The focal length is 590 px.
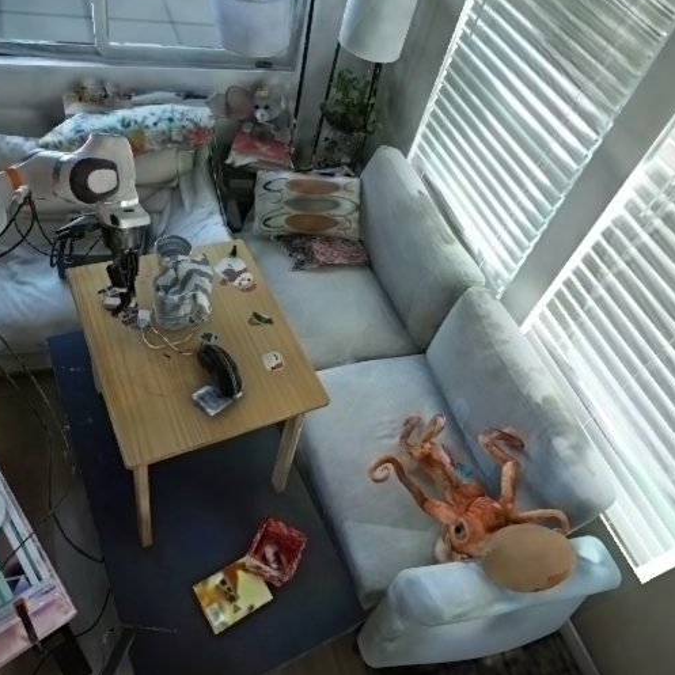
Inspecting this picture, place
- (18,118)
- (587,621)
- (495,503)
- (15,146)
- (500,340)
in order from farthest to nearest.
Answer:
(18,118) → (15,146) → (587,621) → (500,340) → (495,503)

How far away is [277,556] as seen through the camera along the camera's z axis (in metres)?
1.704

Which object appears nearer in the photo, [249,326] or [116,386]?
[116,386]

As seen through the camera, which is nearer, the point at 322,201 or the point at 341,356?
the point at 341,356

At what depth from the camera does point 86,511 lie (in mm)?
2111

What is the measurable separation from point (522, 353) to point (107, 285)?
4.202 feet

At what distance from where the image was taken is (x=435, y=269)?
2.257 metres

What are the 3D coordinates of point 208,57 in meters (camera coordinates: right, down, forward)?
(-0.589, -1.278, 2.655)

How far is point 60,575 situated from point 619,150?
2177mm

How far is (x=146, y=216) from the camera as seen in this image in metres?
1.202

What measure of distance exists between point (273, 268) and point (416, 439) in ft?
2.978

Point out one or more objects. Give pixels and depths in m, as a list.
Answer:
- yellow book (226, 603): 1.649 m
- patterned cushion (321, 205): 2.552 m
- striped cloth (188, 272): 1.460 m
- small silvery packet (209, 397): 1.398 m

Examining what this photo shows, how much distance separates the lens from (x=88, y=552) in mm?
2033

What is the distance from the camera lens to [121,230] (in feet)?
4.027

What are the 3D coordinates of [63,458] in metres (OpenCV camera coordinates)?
(-1.011, 0.443, 2.206)

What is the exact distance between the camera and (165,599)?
163.0cm

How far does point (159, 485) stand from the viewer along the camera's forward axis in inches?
71.50

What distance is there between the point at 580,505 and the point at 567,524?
0.076 metres
